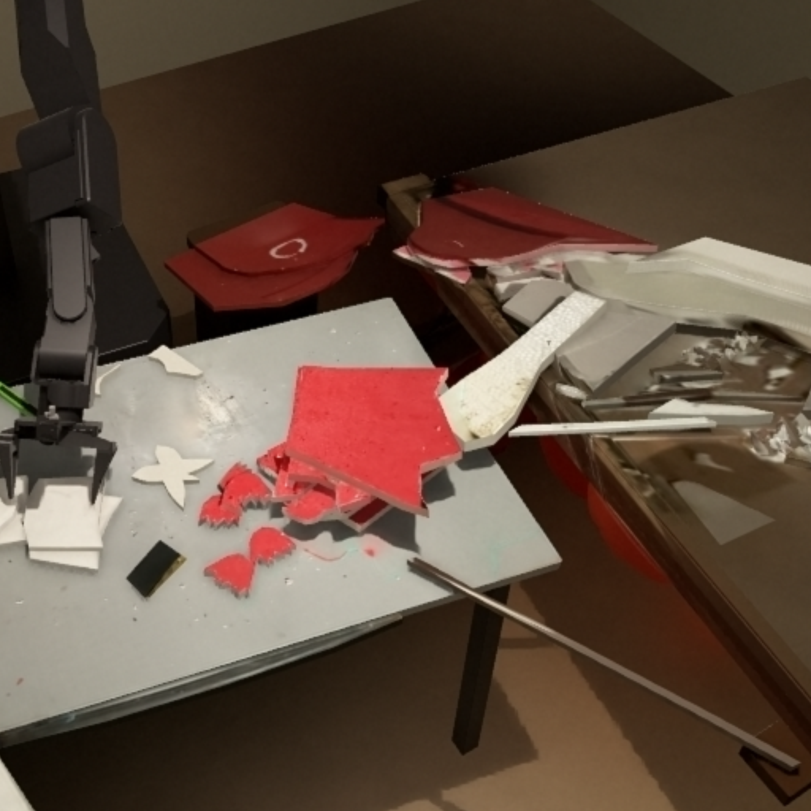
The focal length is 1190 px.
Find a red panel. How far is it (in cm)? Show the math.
Position in the image: (246, 292)
Edges: (179, 280), (337, 281)
Size in the image = √((337 − 179)² + (281 − 280)²) = 158 px
Actual size ≈ 27.1 cm
Depth = focal length × actual size ÷ size in the image = 1190 × 27.1 ÷ 158 = 204.1 cm
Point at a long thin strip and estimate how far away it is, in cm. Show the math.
Position in the image: (502, 609)
Edges: (410, 559), (798, 767)
Size in the image = √((798 − 410)² + (767 − 559)²) = 440 px
Actual size ≈ 48.2 cm
Depth = focal length × actual size ÷ size in the image = 1190 × 48.2 ÷ 440 = 130.4 cm
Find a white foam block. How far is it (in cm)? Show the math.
Position in the image: (54, 506)
Edges: (25, 513), (101, 513)
Size in the image = 101 − 25 = 76 px
Actual size ≈ 9.5 cm
Depth = focal length × actual size ÷ size in the image = 1190 × 9.5 ÷ 76 = 148.8 cm
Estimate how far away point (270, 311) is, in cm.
215.2
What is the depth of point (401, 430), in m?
1.529
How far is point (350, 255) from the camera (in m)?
2.097
